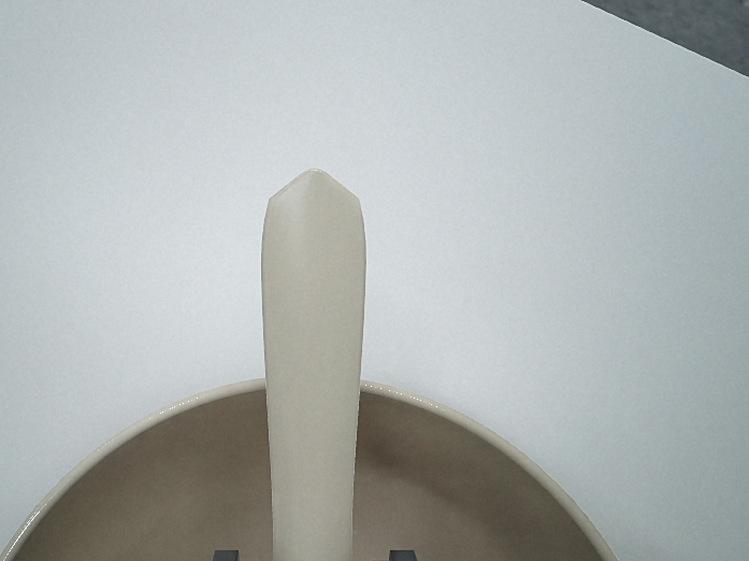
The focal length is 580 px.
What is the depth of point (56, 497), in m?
0.128
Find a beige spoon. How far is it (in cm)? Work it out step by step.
Location: (305, 304)
Endpoints: (268, 427), (356, 427)
Size in pixels = 356 - 268 = 88 px
True size ~ 1.3 cm
Distance from the camera = focal length * true size / size in pixels = 580 * 1.3 / 88 = 8.6 cm
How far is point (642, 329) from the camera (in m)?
0.206
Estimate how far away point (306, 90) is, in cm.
23.0
